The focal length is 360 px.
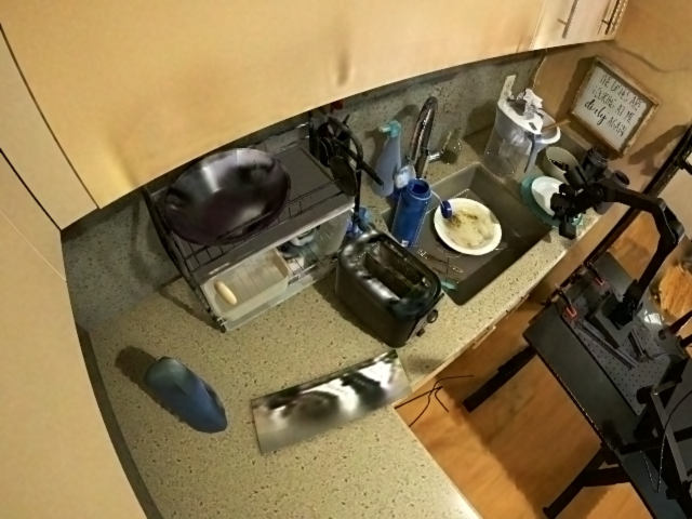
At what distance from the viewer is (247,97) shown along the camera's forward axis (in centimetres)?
39.9

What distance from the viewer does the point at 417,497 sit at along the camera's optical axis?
0.69 metres

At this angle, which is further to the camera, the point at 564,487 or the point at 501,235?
the point at 564,487

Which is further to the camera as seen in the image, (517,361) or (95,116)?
(517,361)

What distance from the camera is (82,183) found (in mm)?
337

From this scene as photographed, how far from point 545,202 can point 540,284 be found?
2.918 feet

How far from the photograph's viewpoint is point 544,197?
1.21m

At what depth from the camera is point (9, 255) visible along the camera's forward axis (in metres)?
0.20

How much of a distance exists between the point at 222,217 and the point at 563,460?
1.98 m

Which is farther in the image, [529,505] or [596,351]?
[529,505]

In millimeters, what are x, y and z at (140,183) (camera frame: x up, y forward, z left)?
(94, 387, 254)

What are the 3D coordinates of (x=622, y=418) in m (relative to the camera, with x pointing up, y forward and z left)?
(-0.504, 0.825, -0.873)

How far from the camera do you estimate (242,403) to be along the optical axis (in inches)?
31.52

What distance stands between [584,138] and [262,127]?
1428mm

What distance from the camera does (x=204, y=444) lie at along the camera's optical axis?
737 mm

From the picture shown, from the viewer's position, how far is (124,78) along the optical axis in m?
0.28

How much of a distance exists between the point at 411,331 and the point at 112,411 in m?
0.80
